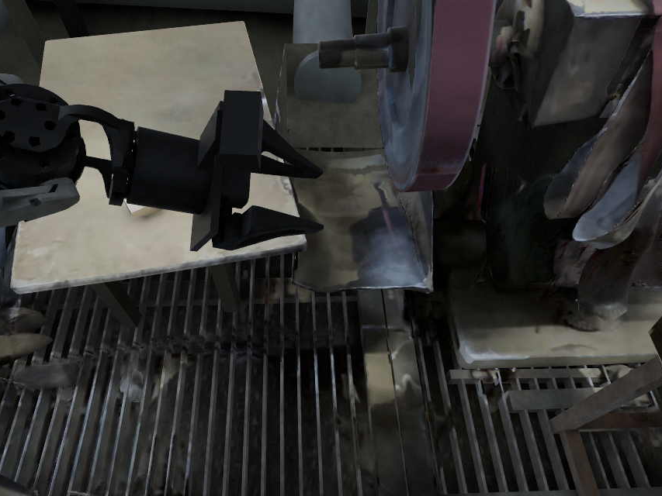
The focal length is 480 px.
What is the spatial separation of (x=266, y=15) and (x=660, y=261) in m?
1.310

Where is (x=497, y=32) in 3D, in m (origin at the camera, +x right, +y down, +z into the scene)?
(0.179, -0.234, 0.527)

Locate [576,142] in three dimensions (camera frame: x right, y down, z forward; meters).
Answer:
(0.322, -0.138, 0.646)

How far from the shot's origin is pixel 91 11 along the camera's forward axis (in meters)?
1.553

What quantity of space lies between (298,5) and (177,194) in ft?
3.087

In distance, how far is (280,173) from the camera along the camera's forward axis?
42.0cm

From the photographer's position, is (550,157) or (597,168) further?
(550,157)

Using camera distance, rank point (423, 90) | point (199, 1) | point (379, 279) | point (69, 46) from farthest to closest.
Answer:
point (199, 1)
point (69, 46)
point (379, 279)
point (423, 90)

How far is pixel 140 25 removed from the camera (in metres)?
1.516

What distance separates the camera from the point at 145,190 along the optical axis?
1.078ft

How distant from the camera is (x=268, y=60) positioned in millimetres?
1434

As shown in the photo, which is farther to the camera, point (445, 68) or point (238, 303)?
point (238, 303)

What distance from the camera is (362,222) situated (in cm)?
89.0

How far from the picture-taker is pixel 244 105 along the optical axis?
0.285 meters

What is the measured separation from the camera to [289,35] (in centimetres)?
150.6

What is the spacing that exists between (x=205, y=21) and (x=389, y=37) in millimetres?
1224

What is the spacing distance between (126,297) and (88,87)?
14.76 inches
